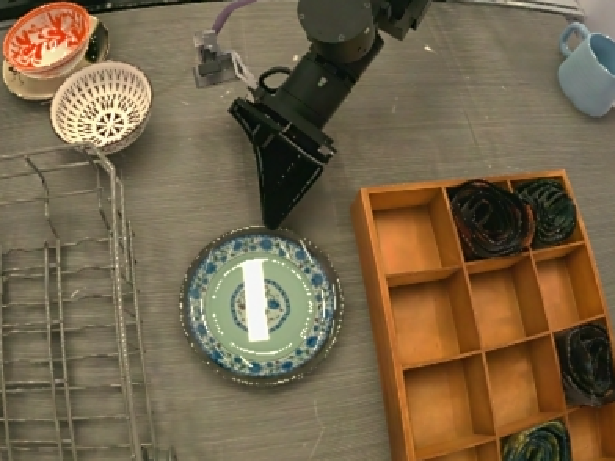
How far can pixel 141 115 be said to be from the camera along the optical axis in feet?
1.505

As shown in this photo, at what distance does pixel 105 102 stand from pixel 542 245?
0.509 metres

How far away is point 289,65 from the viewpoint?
21.30 inches

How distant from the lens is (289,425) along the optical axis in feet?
1.304

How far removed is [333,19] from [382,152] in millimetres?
219

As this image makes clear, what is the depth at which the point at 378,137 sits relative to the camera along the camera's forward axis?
51.9 centimetres

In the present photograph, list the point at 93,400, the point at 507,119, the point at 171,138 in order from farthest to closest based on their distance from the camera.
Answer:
1. the point at 507,119
2. the point at 171,138
3. the point at 93,400

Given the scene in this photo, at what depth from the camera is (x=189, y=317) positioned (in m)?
0.404

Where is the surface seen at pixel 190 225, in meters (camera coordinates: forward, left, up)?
(0.452, 0.118, 0.005)

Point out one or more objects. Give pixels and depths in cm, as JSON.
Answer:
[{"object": "patterned plate", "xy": [250, 287], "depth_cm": 43.3}, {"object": "light blue mug", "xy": [601, 72], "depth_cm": 51.7}, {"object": "orange wooden compartment box", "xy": [491, 378], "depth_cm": 43.1}, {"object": "white patterned bowl", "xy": [115, 118], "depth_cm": 47.0}]

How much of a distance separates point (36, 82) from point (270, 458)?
512 mm

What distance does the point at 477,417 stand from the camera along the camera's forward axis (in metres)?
0.401

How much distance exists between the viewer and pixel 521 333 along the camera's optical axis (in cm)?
45.2

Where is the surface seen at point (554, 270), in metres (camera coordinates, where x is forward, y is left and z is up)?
(0.484, -0.291, -0.051)

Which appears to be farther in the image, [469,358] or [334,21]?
[469,358]

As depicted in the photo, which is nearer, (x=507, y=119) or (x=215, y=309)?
(x=215, y=309)

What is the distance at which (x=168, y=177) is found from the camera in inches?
18.39

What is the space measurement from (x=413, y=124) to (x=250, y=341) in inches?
12.42
